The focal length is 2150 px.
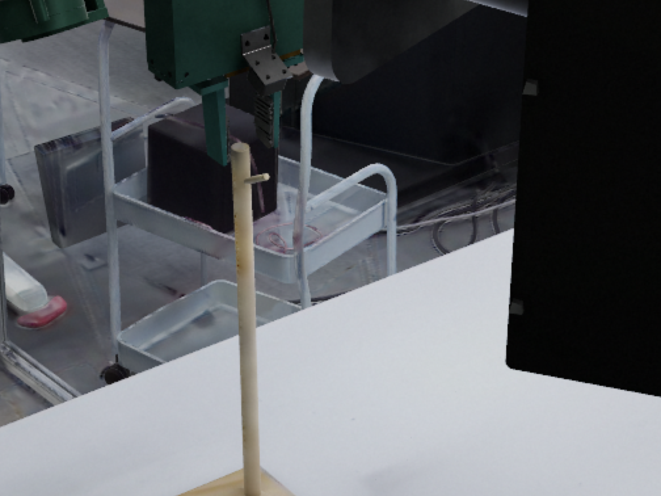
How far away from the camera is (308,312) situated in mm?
2288

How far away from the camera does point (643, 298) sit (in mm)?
929

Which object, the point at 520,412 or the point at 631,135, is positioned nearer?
the point at 631,135

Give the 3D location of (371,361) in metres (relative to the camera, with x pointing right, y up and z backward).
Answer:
(0.042, -0.117, -2.206)

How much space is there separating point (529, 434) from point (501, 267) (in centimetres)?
32.8

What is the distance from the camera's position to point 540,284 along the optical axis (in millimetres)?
942

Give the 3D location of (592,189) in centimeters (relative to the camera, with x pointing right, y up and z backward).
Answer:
(11.1, 2.5, -91.3)

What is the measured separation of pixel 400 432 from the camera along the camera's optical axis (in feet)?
6.871

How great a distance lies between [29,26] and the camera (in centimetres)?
139.1

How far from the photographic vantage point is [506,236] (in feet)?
8.002

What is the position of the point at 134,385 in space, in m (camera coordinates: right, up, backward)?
(-0.198, -0.138, -2.161)

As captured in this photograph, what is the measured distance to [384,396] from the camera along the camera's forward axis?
214.9 centimetres

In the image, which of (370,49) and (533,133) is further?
(370,49)

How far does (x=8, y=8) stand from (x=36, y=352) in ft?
7.394

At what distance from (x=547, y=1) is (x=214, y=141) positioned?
89.8 centimetres

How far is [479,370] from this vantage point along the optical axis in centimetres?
219.3

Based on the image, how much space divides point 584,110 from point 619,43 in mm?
35

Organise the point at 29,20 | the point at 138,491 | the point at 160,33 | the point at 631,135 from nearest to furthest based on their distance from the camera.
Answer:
the point at 631,135, the point at 29,20, the point at 160,33, the point at 138,491

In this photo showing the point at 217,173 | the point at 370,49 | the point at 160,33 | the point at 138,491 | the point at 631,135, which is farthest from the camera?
the point at 217,173

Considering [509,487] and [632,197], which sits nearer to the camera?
[632,197]

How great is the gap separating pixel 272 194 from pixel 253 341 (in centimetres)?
151.6

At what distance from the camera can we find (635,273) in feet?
3.034

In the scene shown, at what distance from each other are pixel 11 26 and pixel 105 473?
0.727m
